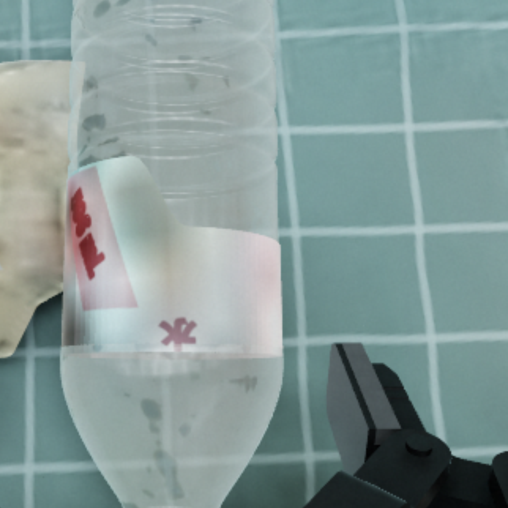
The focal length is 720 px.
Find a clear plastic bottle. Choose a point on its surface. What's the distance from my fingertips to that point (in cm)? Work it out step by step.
Where the fingertips would meet: pixel (161, 361), depth ~ 18.9 cm
Clear plastic bottle: pixel (174, 246), depth ~ 18.7 cm
Forward = object depth - fingertip depth = 18.7 - 18.9 = -0.2 cm
Right of the fingertips ~ 0.3 cm
Down from the fingertips ~ -3.0 cm
Distance = sqrt(forward**2 + right**2 + down**2) = sqrt((-0.2)**2 + 0.3**2 + (-3.0)**2) = 3.0 cm
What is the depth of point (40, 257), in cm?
22.9
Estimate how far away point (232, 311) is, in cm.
18.8
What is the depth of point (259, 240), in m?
0.20
